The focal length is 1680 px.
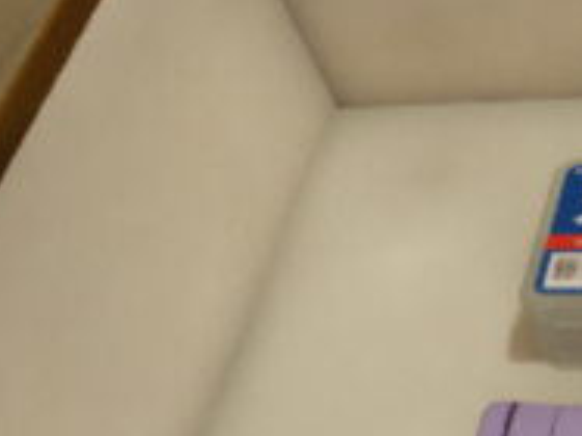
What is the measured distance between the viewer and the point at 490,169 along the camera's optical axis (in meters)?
0.52

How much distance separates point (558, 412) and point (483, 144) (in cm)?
14.0

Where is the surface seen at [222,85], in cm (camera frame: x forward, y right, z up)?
(49.9, -2.0, 3.9)

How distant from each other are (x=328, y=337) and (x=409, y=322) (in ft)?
0.08

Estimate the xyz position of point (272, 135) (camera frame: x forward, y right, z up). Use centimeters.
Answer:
(52.5, -0.6, 2.6)

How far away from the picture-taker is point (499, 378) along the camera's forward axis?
45.6 centimetres

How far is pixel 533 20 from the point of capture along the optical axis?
0.51 metres

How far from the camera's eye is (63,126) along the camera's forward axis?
42.5 cm

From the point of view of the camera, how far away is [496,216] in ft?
1.65

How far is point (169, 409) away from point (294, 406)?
0.04m

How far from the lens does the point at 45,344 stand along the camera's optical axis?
16.34 inches

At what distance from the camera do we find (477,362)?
0.46 meters

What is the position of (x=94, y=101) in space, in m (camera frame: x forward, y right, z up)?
(0.439, -0.051, 0.030)

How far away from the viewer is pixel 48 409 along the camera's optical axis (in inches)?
16.37

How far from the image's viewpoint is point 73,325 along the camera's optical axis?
426 mm
